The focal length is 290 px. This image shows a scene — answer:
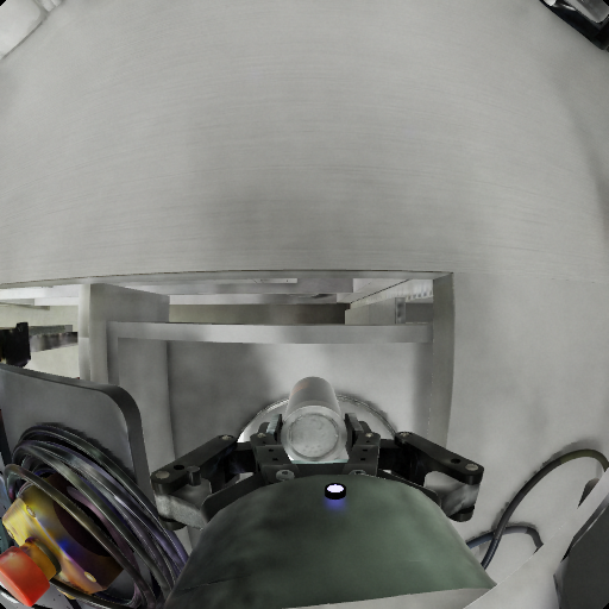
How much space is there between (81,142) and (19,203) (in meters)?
0.102

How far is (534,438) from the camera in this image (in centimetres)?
18.3

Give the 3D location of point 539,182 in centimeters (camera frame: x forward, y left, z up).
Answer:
(19.6, -22.0, 11.4)

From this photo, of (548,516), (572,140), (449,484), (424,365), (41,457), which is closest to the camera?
(449,484)

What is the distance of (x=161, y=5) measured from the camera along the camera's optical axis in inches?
8.42

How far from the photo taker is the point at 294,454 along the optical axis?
6.43 inches

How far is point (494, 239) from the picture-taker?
0.193m

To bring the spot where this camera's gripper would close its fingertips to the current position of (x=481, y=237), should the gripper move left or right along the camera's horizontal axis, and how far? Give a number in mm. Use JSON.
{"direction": "right", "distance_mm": 129}

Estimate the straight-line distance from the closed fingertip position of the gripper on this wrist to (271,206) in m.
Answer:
0.154

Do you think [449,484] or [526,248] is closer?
[449,484]

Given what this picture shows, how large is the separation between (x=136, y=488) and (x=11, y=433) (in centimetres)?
14.8

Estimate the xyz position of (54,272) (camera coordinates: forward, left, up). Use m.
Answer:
(0.193, 0.222, 0.028)

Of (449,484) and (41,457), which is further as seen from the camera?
(41,457)

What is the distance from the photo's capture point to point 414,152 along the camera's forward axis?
19.7 cm

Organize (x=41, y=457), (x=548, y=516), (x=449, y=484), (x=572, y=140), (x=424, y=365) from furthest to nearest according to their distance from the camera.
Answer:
(x=424, y=365) → (x=572, y=140) → (x=548, y=516) → (x=41, y=457) → (x=449, y=484)

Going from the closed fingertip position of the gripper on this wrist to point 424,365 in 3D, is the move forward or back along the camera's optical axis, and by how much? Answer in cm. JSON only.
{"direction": "forward", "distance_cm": 18.9}

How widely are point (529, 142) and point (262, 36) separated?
287 millimetres

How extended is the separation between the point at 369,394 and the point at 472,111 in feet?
1.166

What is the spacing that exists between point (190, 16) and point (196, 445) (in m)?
0.573

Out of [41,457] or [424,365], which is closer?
[41,457]

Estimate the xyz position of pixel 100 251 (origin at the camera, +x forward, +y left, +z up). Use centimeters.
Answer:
(19.3, 16.3, 4.2)

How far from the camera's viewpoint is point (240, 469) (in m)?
0.132

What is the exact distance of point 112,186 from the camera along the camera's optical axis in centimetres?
19.7

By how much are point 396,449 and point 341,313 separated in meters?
0.978

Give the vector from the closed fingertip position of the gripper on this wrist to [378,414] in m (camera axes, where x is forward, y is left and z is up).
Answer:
(0.172, -0.092, -0.062)

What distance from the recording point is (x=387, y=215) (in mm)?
194

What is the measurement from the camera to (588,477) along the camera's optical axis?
0.179 meters
